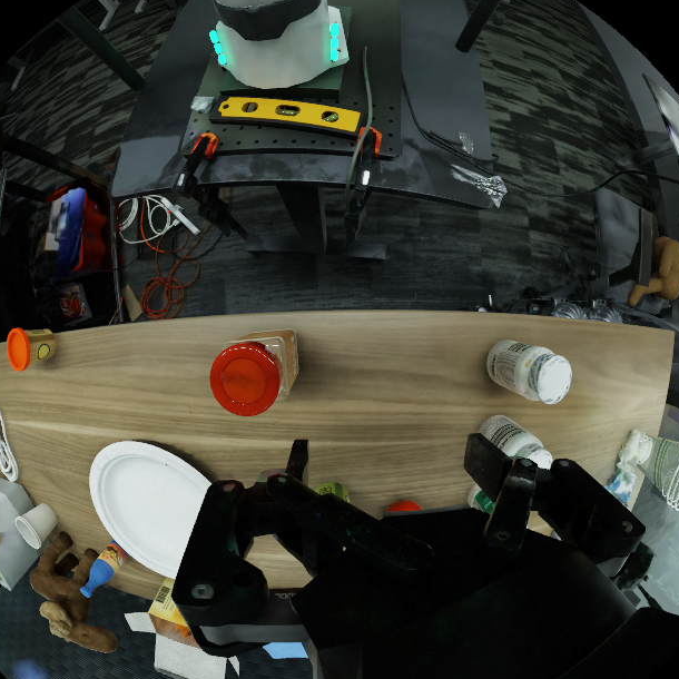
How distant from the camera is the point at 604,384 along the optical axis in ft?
0.951

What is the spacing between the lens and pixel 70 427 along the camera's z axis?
10.88 inches

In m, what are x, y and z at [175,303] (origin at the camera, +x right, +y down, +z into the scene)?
(-0.772, -0.186, 1.308)

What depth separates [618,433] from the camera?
0.299m

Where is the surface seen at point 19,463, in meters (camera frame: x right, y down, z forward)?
(-0.539, 0.189, 0.280)

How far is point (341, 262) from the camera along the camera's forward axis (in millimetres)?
1314

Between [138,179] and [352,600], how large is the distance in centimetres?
52.8

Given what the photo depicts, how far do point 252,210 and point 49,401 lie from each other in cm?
120.3

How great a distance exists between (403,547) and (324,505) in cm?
2.7

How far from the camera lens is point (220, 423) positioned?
28.1 cm

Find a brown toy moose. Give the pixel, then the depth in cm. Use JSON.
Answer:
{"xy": [70, 604], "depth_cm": 18.7}

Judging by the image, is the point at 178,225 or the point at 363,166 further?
the point at 178,225

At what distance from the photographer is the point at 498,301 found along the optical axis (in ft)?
4.427

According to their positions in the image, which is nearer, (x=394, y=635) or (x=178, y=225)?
(x=394, y=635)

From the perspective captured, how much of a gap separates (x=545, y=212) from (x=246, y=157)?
1.619 meters

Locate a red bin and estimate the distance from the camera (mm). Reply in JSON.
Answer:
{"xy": [86, 249], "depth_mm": 963}

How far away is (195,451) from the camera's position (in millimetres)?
283

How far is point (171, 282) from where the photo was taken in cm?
129.7

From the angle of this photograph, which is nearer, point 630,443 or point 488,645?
point 488,645
